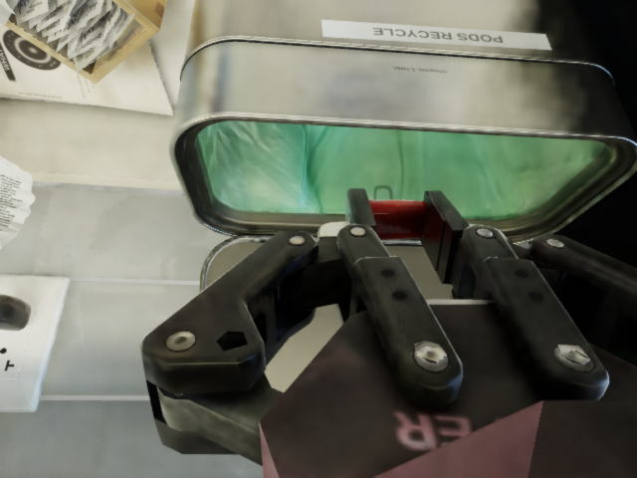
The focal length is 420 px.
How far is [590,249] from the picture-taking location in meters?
0.12

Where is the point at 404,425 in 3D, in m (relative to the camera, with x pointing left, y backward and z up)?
(-0.014, -0.067, -0.030)

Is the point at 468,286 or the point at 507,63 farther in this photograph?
the point at 507,63

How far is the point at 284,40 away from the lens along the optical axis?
201 millimetres

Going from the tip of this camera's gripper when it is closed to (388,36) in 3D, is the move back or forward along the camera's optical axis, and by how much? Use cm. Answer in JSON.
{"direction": "forward", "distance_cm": 3.8}

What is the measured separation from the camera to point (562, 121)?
0.20 m

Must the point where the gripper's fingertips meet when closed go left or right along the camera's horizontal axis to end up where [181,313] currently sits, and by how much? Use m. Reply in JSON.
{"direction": "left", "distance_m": 0.058}

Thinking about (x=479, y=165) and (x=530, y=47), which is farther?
(x=479, y=165)

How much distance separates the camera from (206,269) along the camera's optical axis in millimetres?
277

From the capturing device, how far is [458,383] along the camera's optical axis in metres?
0.07

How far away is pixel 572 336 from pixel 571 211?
0.719 feet

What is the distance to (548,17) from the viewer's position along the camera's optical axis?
229 millimetres

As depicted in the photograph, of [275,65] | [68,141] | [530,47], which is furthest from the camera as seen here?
[68,141]

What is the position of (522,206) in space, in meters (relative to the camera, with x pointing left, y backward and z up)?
(-0.146, -0.301, 0.023)

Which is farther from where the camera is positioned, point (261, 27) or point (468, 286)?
point (261, 27)

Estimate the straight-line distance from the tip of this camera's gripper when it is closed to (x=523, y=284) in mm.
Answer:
81

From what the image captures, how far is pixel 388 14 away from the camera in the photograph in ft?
0.71

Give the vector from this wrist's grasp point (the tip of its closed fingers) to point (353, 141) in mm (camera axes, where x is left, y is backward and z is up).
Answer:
(2, -145, 63)

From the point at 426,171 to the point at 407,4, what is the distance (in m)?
0.12

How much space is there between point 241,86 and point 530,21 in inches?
6.35

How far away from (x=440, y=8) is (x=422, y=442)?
22.7 cm

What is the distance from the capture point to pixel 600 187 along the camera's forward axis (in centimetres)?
23.9

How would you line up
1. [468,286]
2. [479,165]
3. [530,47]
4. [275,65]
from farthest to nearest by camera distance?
[479,165] > [530,47] > [275,65] > [468,286]

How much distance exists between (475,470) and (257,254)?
7.9 cm

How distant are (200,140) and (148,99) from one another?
257 millimetres

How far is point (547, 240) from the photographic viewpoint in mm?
123

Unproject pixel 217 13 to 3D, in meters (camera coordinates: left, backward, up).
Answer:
(0.051, -0.211, 0.114)
